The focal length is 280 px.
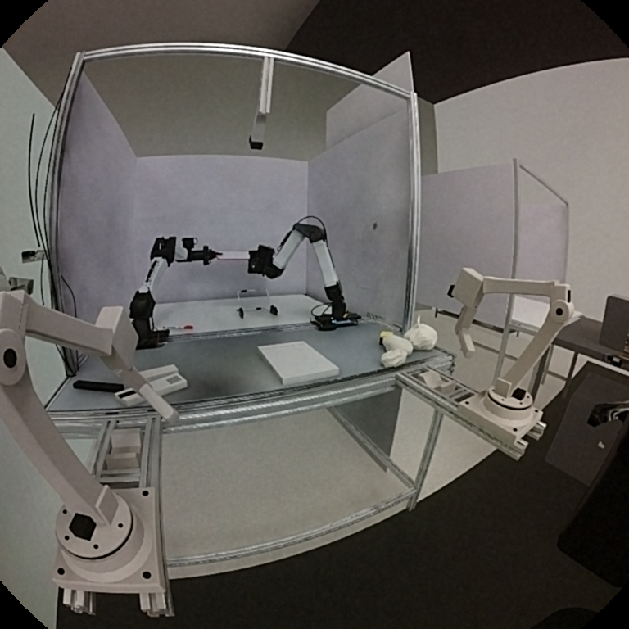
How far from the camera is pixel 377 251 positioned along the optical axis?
4.063 feet

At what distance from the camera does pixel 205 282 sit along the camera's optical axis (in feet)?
5.639

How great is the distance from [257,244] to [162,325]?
2.881ft

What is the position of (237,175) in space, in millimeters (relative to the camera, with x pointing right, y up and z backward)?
(-493, 894, -1635)

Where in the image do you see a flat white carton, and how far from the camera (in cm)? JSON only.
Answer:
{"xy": [299, 366], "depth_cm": 72.3}

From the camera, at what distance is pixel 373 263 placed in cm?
127.0

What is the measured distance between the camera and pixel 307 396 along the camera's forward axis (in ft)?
2.124

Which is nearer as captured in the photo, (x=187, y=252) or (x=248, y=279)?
(x=187, y=252)

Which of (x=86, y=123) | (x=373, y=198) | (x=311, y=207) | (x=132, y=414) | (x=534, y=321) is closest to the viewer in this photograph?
(x=132, y=414)

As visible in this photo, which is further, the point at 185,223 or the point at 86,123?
the point at 185,223

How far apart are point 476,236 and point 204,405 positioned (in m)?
1.726

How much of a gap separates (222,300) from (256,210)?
630 mm

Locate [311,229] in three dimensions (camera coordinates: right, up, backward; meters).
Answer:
(-0.012, 0.344, -1.118)

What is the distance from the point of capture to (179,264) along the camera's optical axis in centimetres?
162.4

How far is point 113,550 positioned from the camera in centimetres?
16.1

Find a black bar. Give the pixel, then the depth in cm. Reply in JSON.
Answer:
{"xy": [107, 386], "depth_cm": 54.6}

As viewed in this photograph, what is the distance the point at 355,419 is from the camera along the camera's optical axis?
1.558 meters

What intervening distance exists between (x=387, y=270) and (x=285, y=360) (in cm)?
66.0

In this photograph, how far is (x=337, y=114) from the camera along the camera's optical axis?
1.422 metres
